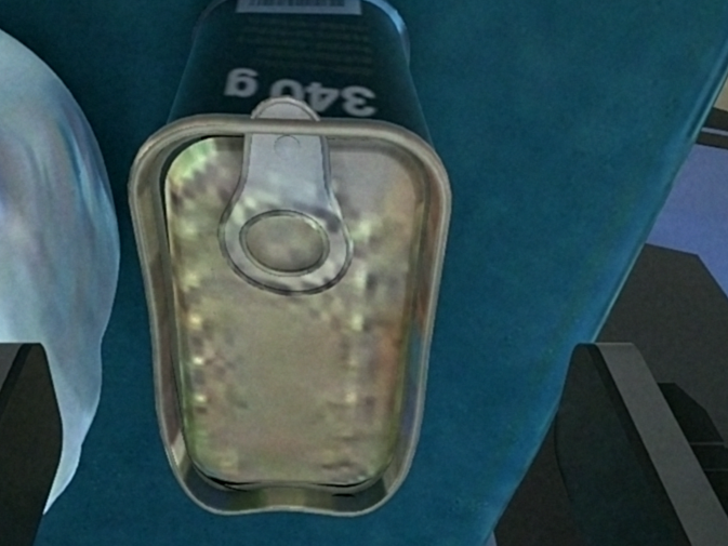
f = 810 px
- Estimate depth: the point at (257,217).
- approximately 14.1 centimeters
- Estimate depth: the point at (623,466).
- approximately 9.7 centimeters
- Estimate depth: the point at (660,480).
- approximately 9.1 centimeters
